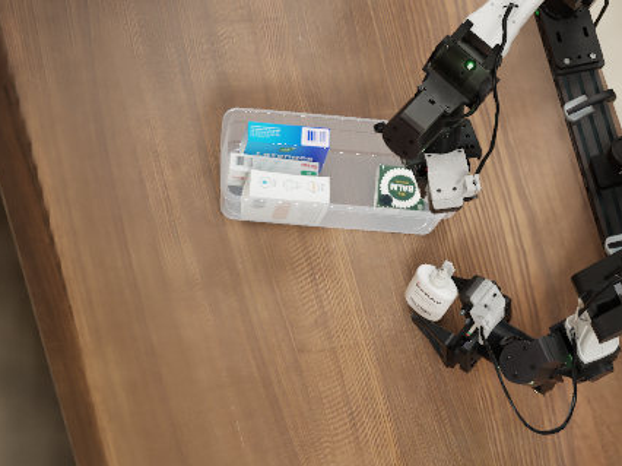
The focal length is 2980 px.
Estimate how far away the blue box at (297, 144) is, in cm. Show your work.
Physical size ≈ 11.5 cm
Endpoints: (245, 131), (328, 152)
Size in pixels = √((328 - 245)² + (152 - 131)²) = 86 px
Depth = focal length × physical size / size in pixels = 2980 × 11.5 / 86 = 398.5 cm
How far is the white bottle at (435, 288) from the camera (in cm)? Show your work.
Physical size ≈ 6.4 cm
Endpoints: (413, 276), (454, 299)
Size in pixels = √((454 - 413)² + (299 - 276)²) = 47 px
Depth = focal length × physical size / size in pixels = 2980 × 6.4 / 47 = 405.8 cm
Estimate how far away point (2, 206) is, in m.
4.72
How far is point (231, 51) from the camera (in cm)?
407.3
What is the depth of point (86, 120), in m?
4.00
